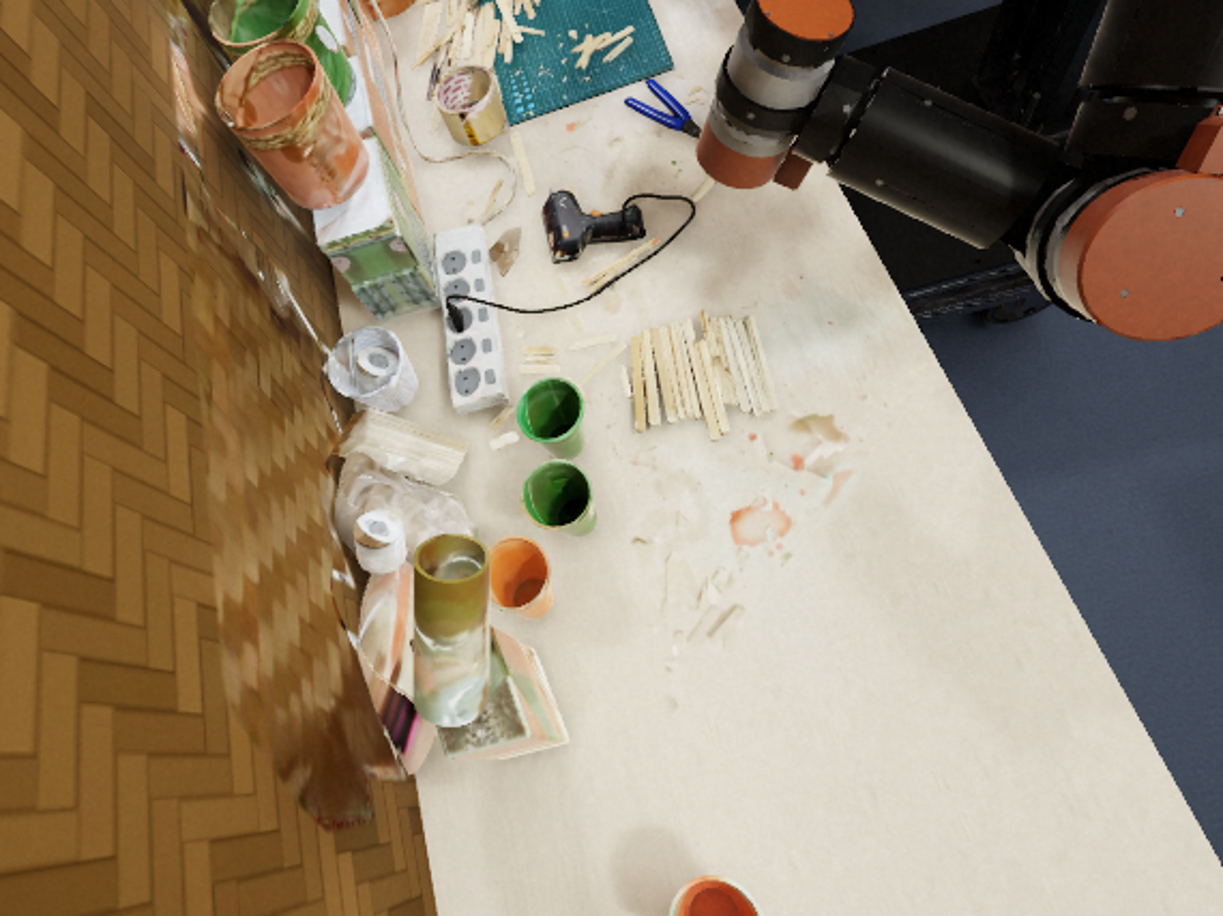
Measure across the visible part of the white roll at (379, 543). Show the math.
Real size ≈ 5.8 cm
Opposite edges: (374, 510), (385, 572)
Size in the image = sqrt((385 - 374)^2 + (572 - 510)^2) = 63 px
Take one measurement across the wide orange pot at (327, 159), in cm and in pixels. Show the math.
Real size ≈ 9.8 cm
Opposite edges: (249, 152), (340, 102)
Size in the image = sqrt((340 - 249)^2 + (152 - 102)^2) = 104 px
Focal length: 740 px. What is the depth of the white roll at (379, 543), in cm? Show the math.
Distance = focal length * real size / size in the image = 740 * 5.8 / 63 = 68.1 cm
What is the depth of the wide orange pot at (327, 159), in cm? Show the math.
Distance = focal length * real size / size in the image = 740 * 9.8 / 104 = 69.7 cm
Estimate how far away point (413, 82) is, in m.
1.069
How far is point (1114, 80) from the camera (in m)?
0.410
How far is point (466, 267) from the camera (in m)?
0.895
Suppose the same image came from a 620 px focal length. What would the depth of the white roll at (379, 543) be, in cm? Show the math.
Distance = focal length * real size / size in the image = 620 * 5.8 / 63 = 57.1 cm
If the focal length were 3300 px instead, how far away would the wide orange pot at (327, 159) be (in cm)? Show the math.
Distance = focal length * real size / size in the image = 3300 * 9.8 / 104 = 311.0 cm
